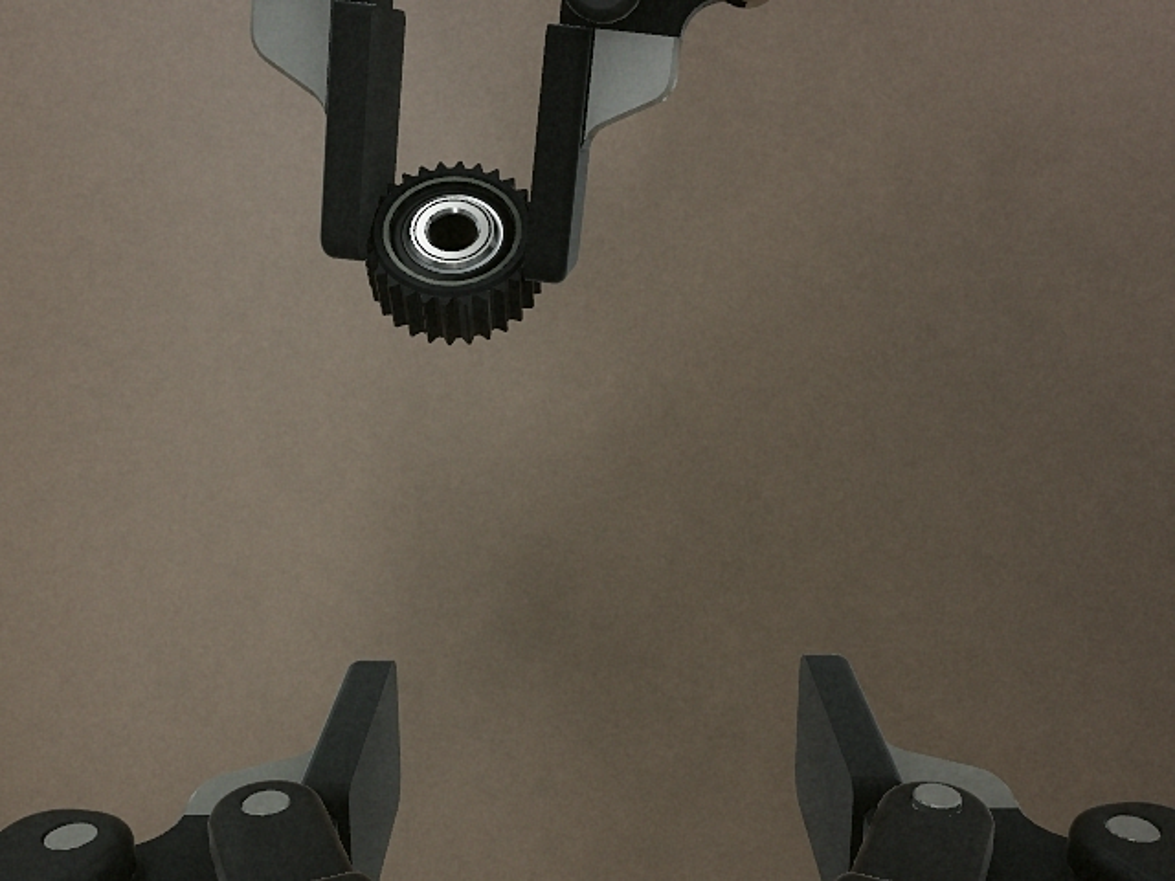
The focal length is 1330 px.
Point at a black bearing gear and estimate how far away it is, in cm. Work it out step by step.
Pixel: (443, 235)
Opposite edges: (437, 163), (462, 337)
Size in the image = √((462 - 437)² + (337 - 163)²) = 176 px
Real size ≈ 2.9 cm
Distance from the camera = focal length · real size / size in the image = 1330 · 2.9 / 176 = 21.9 cm
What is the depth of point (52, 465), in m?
0.29
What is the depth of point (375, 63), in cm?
19.8
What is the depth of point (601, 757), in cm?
25.8
